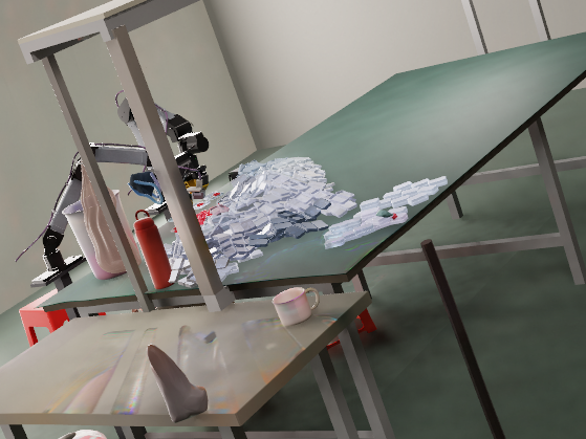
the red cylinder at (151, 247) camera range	3.68 m
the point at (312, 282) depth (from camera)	3.37 m
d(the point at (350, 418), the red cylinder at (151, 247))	0.79 m
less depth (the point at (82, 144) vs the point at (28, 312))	the point at (82, 144)
